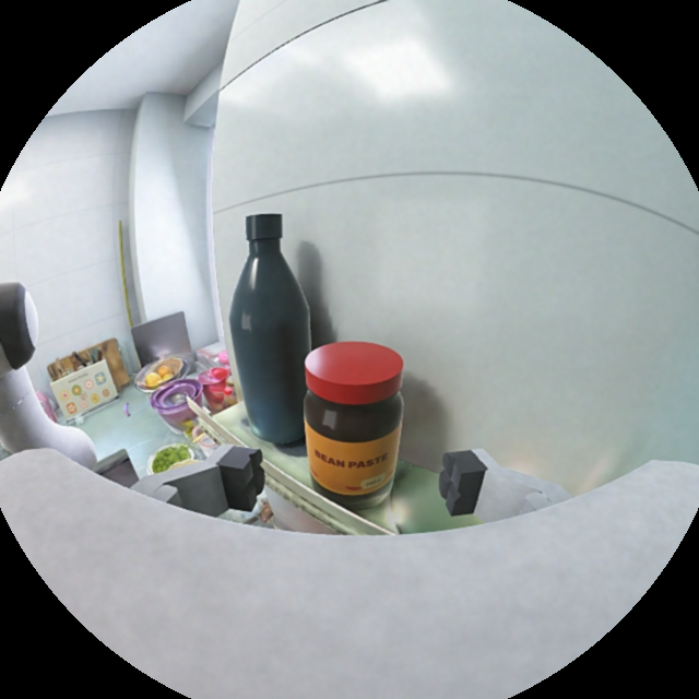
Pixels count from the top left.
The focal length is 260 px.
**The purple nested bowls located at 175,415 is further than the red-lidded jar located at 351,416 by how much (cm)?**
65.0

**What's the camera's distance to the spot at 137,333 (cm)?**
98.9

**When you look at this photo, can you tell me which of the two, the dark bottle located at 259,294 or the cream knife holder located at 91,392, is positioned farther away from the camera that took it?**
cream knife holder

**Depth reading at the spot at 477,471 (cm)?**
6.8

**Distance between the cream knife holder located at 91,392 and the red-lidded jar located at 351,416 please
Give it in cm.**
148.7

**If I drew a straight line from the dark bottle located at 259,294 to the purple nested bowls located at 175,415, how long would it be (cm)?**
86.8

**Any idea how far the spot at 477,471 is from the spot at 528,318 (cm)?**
11.5

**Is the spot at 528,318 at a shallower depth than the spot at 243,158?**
Yes

